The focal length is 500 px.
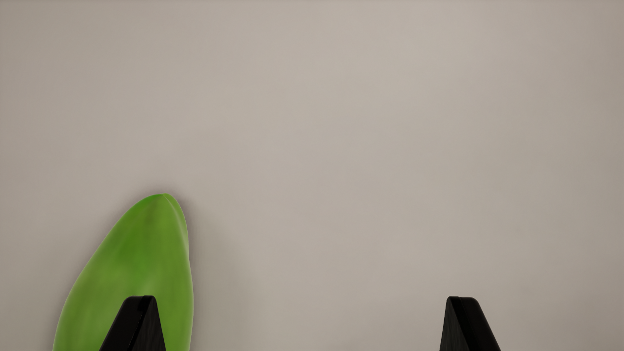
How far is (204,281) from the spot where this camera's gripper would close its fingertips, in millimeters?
104

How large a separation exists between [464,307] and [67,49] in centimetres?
19.9

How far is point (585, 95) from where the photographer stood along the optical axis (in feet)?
0.79

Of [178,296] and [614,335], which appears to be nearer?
[178,296]

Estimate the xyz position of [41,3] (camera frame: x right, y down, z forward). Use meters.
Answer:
(-0.120, -0.076, 0.221)

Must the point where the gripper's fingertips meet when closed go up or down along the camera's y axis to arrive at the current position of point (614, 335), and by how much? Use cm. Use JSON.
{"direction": "down", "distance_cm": 4.2}

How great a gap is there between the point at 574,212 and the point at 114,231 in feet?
0.68

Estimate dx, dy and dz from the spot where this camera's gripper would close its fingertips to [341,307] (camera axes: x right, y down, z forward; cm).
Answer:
(1.6, 2.6, 9.7)

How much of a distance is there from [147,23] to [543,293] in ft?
0.73

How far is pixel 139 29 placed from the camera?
0.23 meters

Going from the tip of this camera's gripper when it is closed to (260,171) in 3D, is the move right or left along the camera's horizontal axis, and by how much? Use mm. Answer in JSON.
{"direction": "left", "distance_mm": 21}

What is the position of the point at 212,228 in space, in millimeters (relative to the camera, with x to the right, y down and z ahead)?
(-45, 24, 224)

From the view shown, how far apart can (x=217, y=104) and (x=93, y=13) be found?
0.223 ft

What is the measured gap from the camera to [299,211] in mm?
228

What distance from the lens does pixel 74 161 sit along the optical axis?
22.0 centimetres

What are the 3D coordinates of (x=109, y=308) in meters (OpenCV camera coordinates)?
(-0.071, 0.047, 0.176)

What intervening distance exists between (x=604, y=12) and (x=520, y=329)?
158 mm

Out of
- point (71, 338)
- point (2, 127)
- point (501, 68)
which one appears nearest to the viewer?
point (71, 338)

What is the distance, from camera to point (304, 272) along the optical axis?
8.92 inches

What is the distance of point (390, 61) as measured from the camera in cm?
23.4

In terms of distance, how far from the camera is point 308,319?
0.23 meters

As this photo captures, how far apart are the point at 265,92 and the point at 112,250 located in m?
0.09

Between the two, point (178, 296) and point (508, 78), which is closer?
point (178, 296)

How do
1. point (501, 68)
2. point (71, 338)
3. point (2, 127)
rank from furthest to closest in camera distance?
point (501, 68), point (2, 127), point (71, 338)

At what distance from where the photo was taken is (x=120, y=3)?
224mm

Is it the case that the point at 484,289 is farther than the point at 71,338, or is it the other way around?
the point at 484,289

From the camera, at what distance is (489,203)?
0.772 feet
